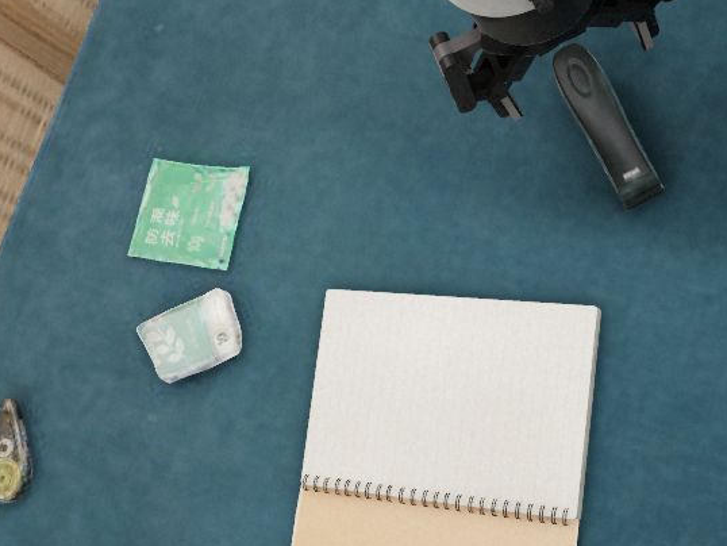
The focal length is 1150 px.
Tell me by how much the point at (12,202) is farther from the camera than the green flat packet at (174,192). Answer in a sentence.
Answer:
The point at (12,202) is farther from the camera than the green flat packet at (174,192) by 16.8 inches.
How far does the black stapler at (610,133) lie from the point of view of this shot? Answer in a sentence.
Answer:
Along the camera's viewing axis, the black stapler at (610,133) is 31.4 inches out.
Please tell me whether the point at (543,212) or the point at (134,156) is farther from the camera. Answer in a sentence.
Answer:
Of the point at (543,212) and the point at (134,156), the one farther from the camera is the point at (134,156).
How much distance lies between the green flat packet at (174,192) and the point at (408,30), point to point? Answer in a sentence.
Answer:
In the real scene, the green flat packet at (174,192) and the point at (408,30) are separated by 9.4 inches, point to point.
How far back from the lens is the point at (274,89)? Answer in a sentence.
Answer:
Seen from the camera, the point at (274,89) lies at a depth of 38.2 inches.
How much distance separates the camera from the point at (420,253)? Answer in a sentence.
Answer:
Judging by eye, the point at (420,253) is 34.6 inches from the camera.
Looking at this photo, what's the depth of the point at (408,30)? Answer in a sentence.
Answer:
In this image, the depth of the point at (408,30) is roughly 36.8 inches.
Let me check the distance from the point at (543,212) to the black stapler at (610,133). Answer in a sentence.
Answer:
distance from the point at (543,212) to the black stapler at (610,133) is roughly 3.2 inches
